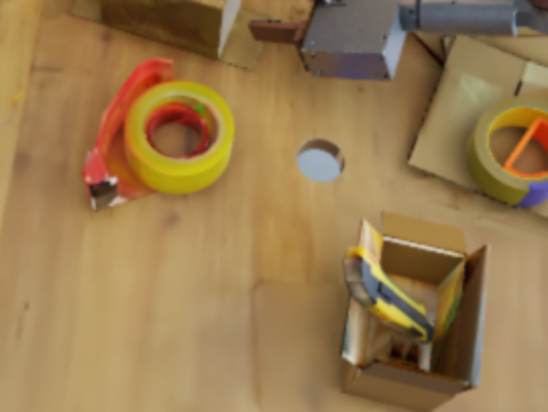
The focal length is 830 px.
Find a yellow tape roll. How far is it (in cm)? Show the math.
Location: (157, 94)
Edge pixels: (179, 80), (179, 193)
Apparent span = 193 - 80 = 113 px
Physical span ≈ 12.1 cm
Depth = focal length × physical span / apparent span = 830 × 12.1 / 113 = 88.9 cm
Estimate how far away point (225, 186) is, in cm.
87.5
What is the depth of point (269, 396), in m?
0.778
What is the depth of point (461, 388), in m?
0.671
